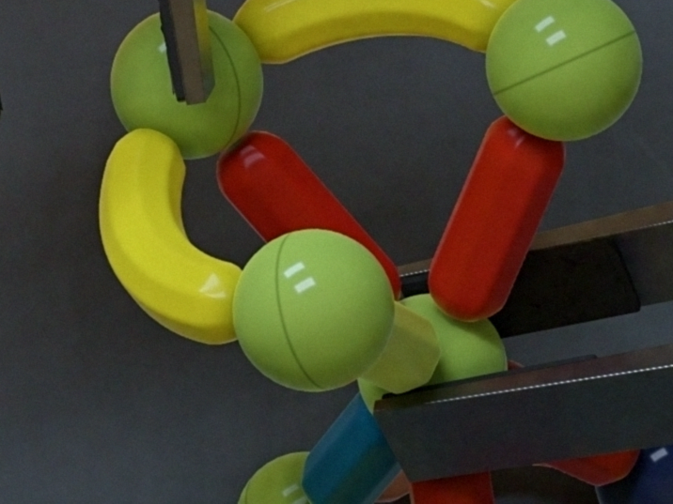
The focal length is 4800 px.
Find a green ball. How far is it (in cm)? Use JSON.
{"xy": [544, 83], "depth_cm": 103.7}
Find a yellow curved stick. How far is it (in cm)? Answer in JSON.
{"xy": [149, 222], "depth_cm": 104.2}
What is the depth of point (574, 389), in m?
1.06
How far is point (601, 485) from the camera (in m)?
1.15
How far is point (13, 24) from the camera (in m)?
1.36
